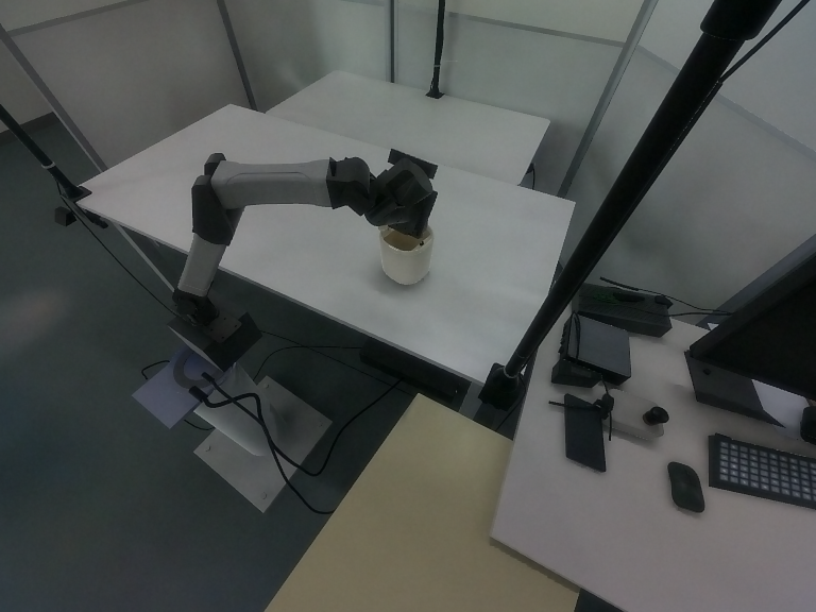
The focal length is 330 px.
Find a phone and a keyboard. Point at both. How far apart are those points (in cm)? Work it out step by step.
Phone: at (589, 436), depth: about 72.9 cm
Keyboard: at (768, 463), depth: about 69.8 cm
Gap in the image plane: about 36.3 cm
Depth gap = 72.9 - 69.8 = 3.1 cm
Straight-line distance = sqrt(gap in the image plane^2 + depth gap^2) = sqrt(36.3^2 + 3.1^2) = 36.4 cm
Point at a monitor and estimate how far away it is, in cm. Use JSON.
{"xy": [785, 359], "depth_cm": 64.7}
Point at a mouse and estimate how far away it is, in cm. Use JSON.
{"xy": [683, 482], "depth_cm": 66.6}
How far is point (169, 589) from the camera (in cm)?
111.9
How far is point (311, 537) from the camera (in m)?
1.212
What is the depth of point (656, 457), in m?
0.718
